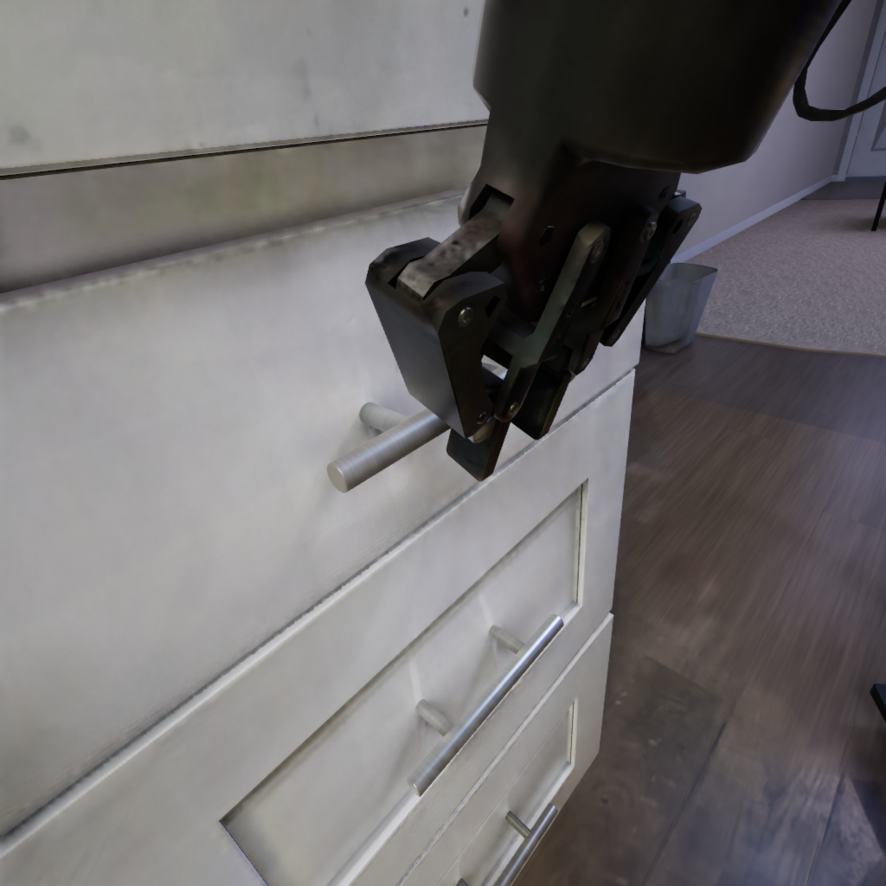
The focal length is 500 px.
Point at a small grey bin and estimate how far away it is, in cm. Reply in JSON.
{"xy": [683, 285], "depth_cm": 190.9}
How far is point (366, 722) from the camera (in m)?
0.297
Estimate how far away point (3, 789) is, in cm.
15.7
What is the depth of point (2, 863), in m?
0.159
